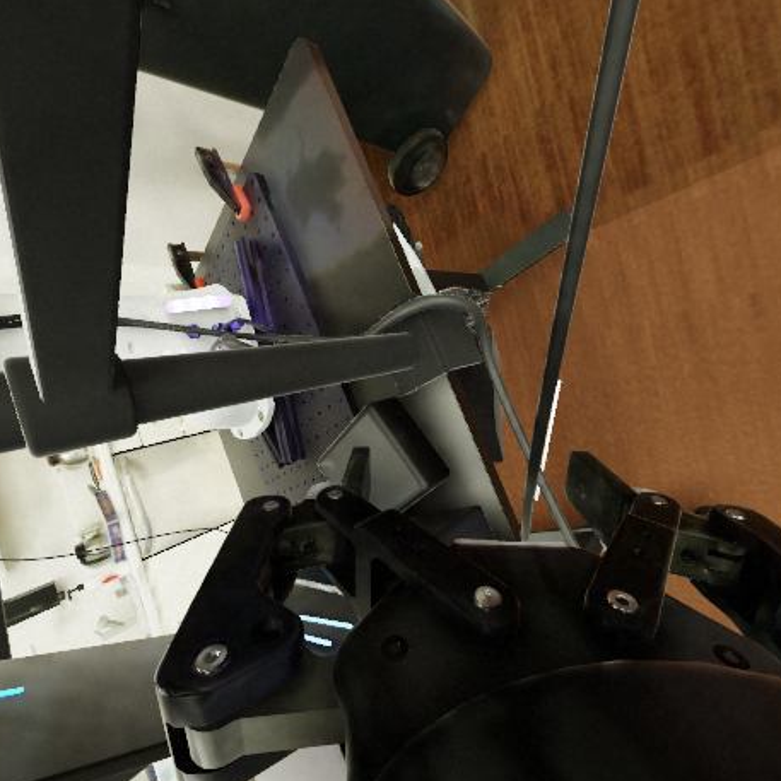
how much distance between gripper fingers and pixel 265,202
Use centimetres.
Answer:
Pixel 265,202 is 44.4 centimetres away.
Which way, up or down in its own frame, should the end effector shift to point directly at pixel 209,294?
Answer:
Move up.
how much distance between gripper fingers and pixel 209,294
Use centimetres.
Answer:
Pixel 209,294 is 43.4 centimetres away.
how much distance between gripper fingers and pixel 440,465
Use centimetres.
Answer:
Pixel 440,465 is 17.9 centimetres away.
